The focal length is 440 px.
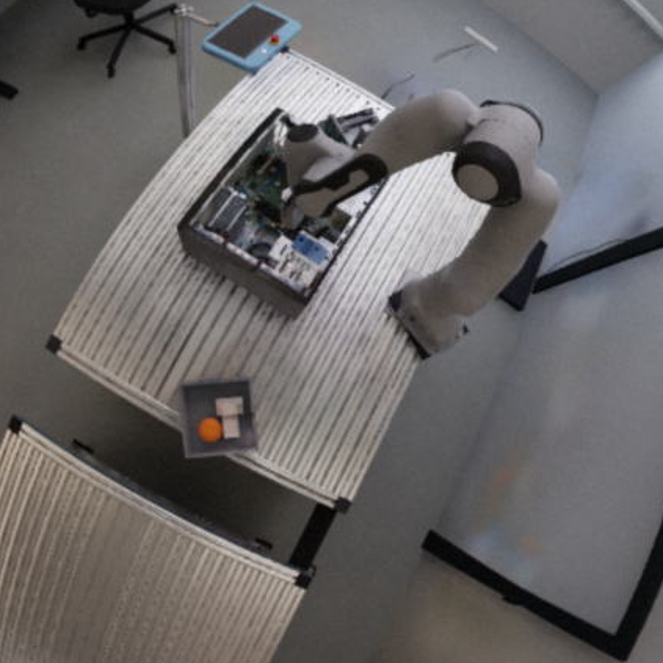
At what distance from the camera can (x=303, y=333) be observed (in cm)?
115.5

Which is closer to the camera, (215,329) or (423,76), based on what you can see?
(215,329)

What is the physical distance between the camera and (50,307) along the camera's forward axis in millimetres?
1731

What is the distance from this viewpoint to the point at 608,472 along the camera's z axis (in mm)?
1163

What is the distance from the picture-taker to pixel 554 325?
6.387 feet

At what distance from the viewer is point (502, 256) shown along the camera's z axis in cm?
75.4

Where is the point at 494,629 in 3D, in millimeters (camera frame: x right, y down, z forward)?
(550, 1054, 1211)

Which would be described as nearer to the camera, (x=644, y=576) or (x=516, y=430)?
(x=644, y=576)

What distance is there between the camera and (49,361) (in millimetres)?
1694

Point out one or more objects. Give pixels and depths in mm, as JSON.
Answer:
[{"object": "pendant", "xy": [259, 35], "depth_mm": 1242}]

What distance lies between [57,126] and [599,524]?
9.722ft

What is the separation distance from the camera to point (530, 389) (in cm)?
185.8

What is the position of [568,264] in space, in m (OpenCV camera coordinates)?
(1.276, -0.393, 2.121)

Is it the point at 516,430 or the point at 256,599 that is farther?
the point at 516,430

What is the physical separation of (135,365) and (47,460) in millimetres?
355

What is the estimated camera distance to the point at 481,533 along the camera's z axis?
1600mm

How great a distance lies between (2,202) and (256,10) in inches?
60.20

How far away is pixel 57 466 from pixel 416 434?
1.557 m
